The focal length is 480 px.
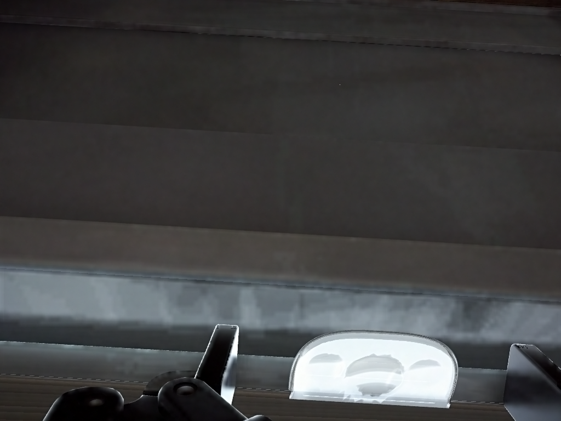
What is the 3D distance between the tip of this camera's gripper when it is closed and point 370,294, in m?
0.02

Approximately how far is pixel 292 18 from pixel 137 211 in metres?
0.60

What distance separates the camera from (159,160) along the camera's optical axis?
0.29m

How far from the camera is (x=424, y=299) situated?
0.17 m

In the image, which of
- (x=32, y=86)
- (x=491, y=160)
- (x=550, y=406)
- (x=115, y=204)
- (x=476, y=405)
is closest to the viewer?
(x=550, y=406)

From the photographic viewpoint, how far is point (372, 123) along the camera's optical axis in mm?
547

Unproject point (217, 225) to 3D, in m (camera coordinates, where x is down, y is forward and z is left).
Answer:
(0.008, 0.249, 0.033)

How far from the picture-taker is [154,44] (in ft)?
2.28

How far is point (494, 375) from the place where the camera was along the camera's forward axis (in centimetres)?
16.7

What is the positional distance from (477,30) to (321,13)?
0.25 metres

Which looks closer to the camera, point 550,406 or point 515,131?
point 550,406

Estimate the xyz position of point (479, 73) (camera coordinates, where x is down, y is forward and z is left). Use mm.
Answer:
(-191, 664, -277)

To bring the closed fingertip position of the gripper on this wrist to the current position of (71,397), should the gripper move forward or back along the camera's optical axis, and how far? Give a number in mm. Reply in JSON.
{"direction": "back", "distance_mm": 64}

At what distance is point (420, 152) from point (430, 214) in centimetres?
6.2

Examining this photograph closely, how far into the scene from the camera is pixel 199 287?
0.17 meters

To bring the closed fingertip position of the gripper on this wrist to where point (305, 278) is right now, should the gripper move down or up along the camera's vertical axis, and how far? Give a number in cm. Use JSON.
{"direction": "up", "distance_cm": 2.3}

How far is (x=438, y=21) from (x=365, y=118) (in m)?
0.34

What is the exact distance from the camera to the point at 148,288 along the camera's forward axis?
0.558ft

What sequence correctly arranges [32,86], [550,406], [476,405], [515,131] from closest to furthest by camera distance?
[550,406] → [476,405] → [515,131] → [32,86]

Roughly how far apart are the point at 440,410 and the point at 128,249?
122 mm

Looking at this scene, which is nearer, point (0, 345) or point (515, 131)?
point (0, 345)

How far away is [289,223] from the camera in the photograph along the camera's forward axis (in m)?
0.25

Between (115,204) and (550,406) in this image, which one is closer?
(550,406)

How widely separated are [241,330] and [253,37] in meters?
0.63

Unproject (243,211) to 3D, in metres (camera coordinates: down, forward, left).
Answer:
(0.001, 0.258, 0.020)

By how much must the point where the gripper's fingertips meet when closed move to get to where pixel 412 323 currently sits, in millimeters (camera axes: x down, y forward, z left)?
(-5, 10, -20)

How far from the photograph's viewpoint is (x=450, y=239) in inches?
9.77
